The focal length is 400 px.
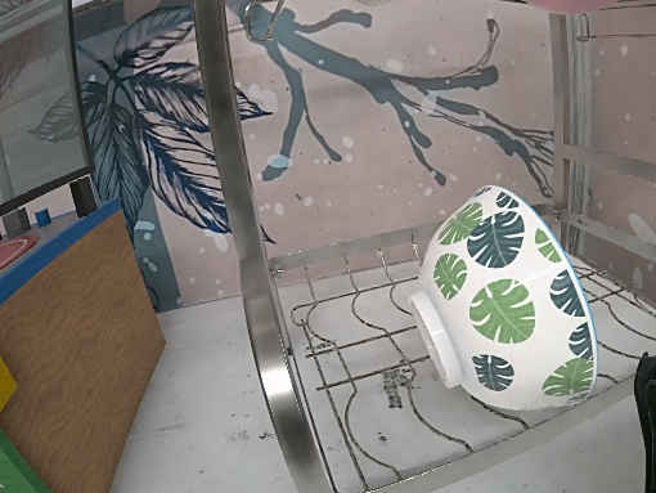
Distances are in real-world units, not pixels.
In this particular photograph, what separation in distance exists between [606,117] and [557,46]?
173 millimetres

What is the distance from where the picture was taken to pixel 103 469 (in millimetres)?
227

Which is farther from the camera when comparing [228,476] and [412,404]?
[228,476]

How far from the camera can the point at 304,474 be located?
0.351 feet

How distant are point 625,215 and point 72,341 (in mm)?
599

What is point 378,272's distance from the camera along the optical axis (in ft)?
1.599

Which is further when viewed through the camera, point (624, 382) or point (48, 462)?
point (48, 462)

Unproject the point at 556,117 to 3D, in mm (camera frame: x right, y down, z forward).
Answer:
(224, -137, 347)

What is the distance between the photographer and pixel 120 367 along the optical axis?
0.975 ft

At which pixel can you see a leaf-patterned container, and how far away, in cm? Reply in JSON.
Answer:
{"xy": [499, 265], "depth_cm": 14.4}

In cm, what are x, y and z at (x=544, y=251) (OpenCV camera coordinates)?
(8.0, 0.1, 13.5)

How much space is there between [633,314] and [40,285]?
49.5 centimetres

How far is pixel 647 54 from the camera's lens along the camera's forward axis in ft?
1.033

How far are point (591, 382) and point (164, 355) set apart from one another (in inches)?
14.96

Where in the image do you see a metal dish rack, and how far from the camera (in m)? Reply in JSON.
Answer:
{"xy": [284, 397], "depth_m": 0.110}

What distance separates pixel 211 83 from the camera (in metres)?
0.133

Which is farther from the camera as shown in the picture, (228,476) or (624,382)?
(228,476)

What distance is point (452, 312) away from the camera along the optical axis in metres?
0.157

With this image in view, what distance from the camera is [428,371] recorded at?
0.301 metres
